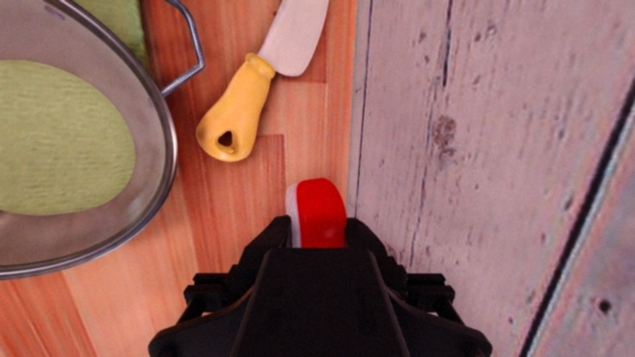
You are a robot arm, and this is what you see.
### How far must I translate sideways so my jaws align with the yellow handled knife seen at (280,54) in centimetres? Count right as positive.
-2

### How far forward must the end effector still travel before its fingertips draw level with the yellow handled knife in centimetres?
2

